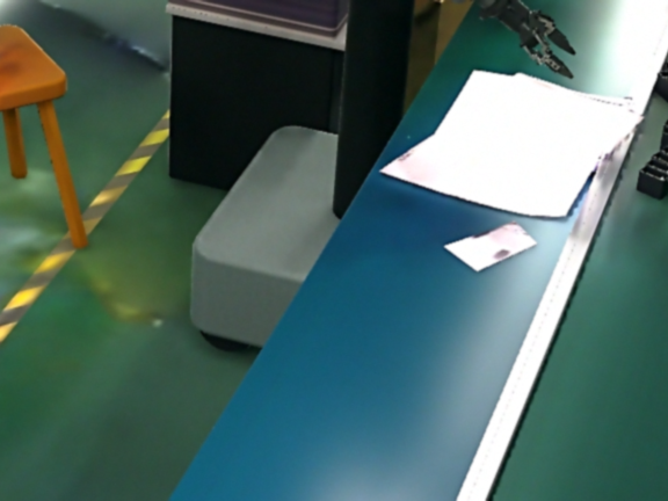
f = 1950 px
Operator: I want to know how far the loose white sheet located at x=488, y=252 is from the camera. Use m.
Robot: Somewhere near 3.17 m.
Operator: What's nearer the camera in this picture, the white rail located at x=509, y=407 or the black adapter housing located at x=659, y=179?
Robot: The white rail is closer.
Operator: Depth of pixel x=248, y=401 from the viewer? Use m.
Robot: 2.80 m.
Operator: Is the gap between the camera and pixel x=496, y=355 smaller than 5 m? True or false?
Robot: True
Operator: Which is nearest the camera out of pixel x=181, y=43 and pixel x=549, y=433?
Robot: It looks like pixel x=549, y=433 is nearer.
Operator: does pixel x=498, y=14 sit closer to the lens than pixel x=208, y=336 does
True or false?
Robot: True
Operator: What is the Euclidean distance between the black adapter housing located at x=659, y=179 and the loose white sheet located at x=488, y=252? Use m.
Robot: ~0.36 m
